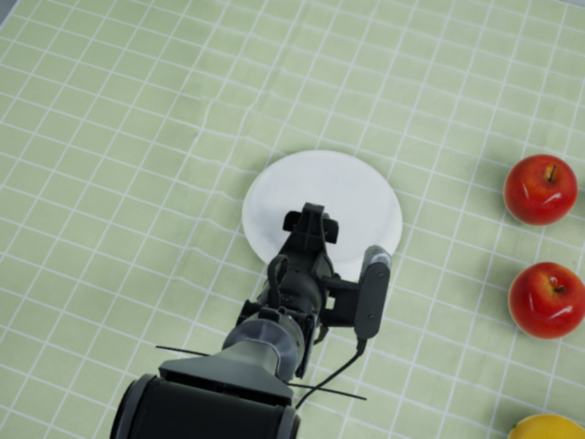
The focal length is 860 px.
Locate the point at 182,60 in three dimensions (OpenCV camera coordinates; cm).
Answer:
(-14.2, -20.4, 111.0)

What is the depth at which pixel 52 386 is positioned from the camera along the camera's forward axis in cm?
91.1

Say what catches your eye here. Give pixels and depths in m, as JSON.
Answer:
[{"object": "red apple", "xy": [557, 295], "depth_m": 0.879}]

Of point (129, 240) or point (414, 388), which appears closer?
point (414, 388)

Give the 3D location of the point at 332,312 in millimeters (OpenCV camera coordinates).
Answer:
(38, 89, 827)

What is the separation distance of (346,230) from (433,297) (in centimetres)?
12.2

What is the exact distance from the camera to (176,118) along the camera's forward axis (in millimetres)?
1068

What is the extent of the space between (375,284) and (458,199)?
0.244 m

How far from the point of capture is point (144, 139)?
3.459ft

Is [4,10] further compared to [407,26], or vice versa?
[4,10]

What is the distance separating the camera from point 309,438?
0.883 m

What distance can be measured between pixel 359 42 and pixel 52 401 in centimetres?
58.2

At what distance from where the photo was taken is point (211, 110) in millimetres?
1073

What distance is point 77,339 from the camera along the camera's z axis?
935mm

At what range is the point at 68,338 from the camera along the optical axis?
0.935m

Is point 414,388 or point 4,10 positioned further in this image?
point 4,10

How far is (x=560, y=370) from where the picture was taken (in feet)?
3.004

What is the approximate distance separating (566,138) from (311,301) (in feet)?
1.500
